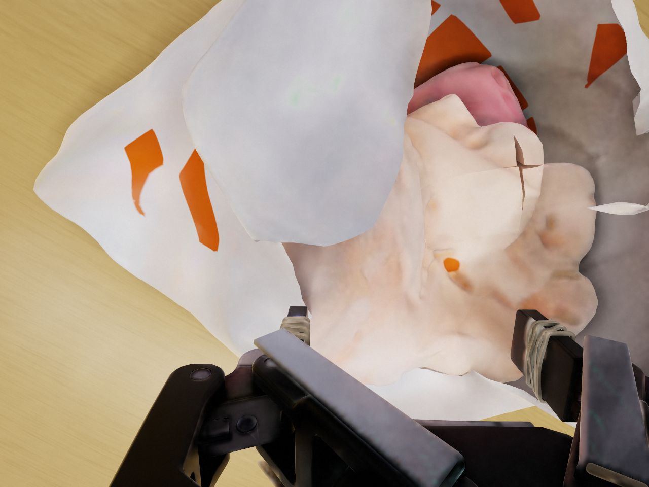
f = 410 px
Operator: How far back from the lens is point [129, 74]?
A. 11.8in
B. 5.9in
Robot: A
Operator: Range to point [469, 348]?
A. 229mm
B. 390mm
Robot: A
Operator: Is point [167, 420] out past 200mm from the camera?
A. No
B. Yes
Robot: A
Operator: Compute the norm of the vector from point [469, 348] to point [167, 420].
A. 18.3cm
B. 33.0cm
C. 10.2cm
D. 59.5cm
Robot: A
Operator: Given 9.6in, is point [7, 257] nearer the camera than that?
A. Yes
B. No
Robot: B
